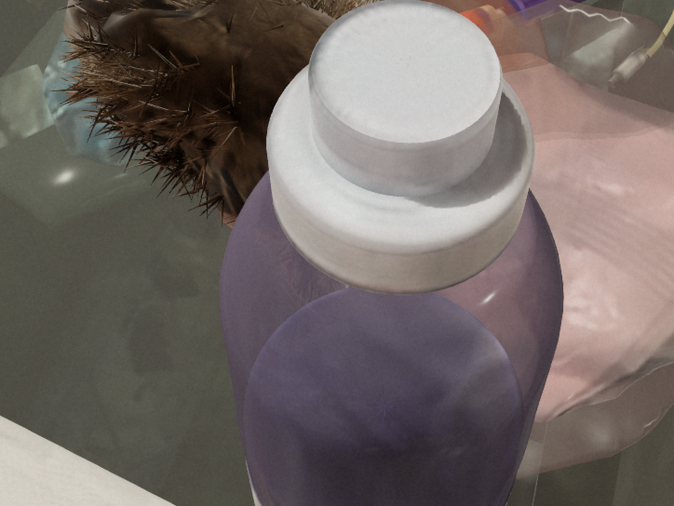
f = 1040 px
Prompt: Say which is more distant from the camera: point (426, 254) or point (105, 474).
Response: point (105, 474)

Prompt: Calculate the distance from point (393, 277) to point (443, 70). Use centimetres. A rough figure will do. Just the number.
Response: 3

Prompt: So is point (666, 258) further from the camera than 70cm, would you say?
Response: nope

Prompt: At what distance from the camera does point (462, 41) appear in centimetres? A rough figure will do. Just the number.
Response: 16

